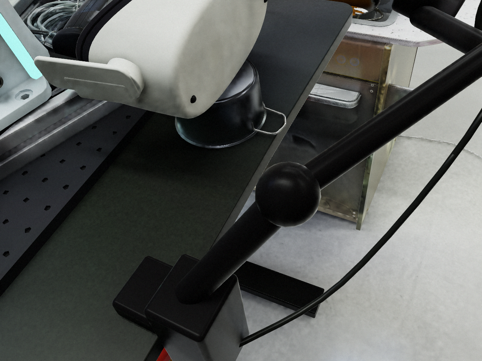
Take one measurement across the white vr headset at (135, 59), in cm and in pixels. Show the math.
Real span ≈ 17.3 cm
Endpoints: (34, 59), (245, 59)
Span in the image = 245 − 34 = 211 px
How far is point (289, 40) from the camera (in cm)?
55.2
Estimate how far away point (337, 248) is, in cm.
116.6
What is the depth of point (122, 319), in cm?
33.4
